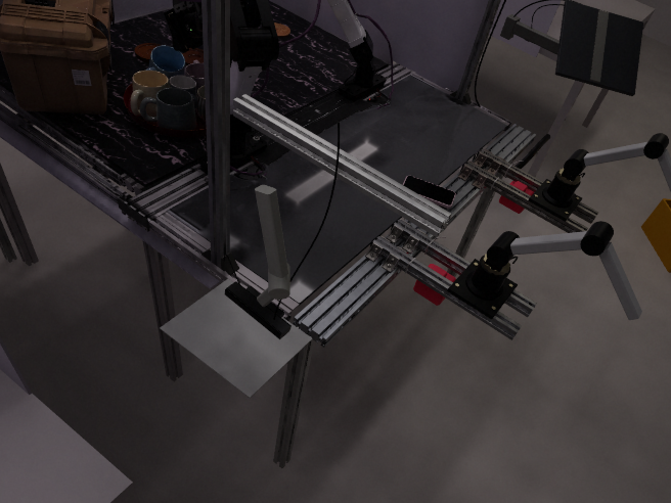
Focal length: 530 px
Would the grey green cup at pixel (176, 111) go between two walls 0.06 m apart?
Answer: no
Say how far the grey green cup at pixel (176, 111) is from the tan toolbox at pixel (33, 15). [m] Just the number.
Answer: 0.37
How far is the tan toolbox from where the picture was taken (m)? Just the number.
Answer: 1.26
